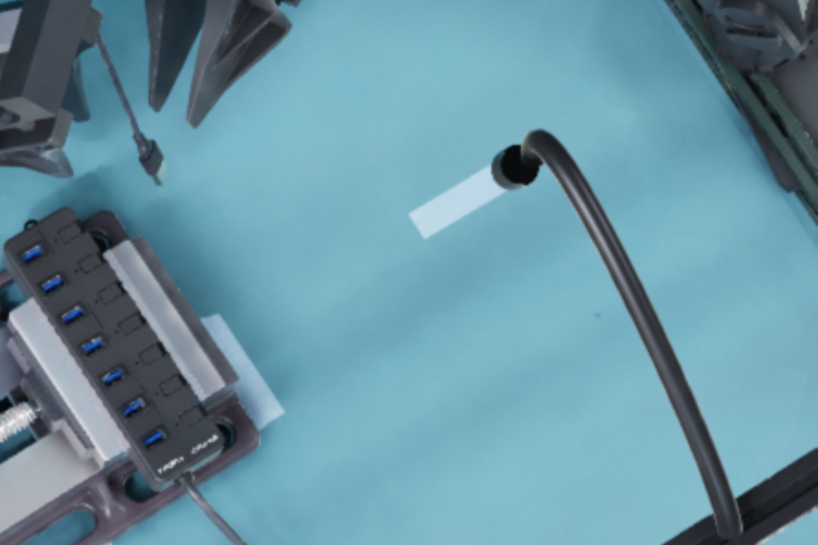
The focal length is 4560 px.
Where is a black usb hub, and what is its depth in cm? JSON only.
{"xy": [35, 265], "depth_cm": 255.2}
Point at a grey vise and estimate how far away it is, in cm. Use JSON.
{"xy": [43, 389], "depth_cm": 254.0}
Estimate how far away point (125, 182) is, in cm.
262.8
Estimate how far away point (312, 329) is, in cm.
261.6
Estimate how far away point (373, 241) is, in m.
2.63
